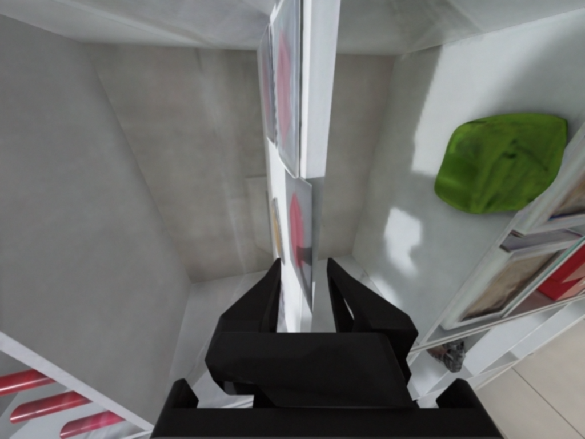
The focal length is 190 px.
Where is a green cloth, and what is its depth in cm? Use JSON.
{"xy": [504, 154], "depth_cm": 19.3}
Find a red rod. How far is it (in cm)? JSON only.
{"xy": [47, 403], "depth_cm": 20.9}
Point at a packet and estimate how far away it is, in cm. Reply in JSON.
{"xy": [296, 213], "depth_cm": 15.4}
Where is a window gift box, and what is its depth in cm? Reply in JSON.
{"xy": [567, 213], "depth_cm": 26.9}
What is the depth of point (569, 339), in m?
0.725
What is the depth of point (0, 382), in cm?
17.4
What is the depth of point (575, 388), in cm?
72.8
